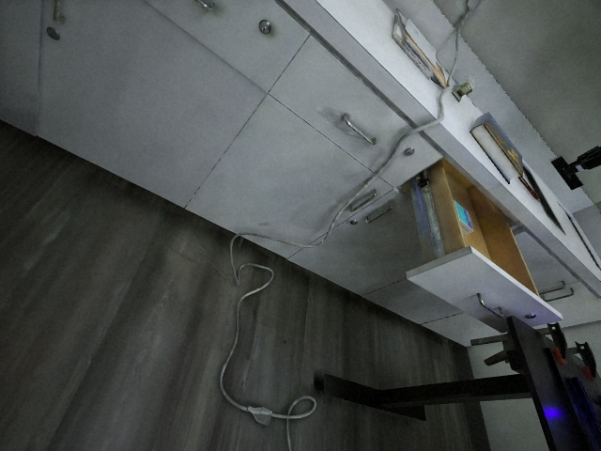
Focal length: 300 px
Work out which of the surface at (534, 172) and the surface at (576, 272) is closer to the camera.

surface at (576, 272)

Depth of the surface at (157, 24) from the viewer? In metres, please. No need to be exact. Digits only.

0.61

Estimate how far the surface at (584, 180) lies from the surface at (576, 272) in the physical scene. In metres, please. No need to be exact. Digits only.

0.70

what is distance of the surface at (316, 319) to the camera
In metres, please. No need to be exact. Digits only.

1.35

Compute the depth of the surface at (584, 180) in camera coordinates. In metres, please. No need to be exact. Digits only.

1.53

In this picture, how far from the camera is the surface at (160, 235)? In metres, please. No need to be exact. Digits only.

1.08

